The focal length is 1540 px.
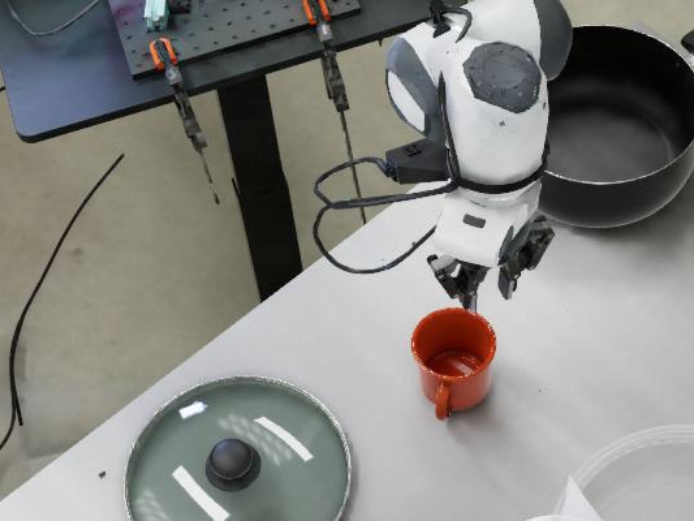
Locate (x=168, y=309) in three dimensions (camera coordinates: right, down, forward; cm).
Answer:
(-33.7, 9.2, 290.6)

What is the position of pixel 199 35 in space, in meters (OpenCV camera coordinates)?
(-0.188, -0.288, 1.970)

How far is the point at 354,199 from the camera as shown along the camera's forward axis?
4.901 ft

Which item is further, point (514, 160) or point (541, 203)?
point (541, 203)

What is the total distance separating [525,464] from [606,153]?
43.5cm

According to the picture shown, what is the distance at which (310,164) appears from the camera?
10.094 ft

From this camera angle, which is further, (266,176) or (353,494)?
(266,176)

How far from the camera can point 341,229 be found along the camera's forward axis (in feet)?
9.77

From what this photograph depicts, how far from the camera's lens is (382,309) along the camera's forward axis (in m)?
1.78

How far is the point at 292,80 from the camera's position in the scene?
10.528 ft

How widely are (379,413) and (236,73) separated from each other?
50.5 centimetres

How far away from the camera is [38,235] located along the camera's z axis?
303.2 cm

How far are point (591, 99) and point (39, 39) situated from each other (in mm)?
718

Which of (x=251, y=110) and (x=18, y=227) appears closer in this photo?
(x=251, y=110)

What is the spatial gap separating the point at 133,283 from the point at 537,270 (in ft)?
4.33

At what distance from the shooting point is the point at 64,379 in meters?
2.84

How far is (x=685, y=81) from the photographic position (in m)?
1.83
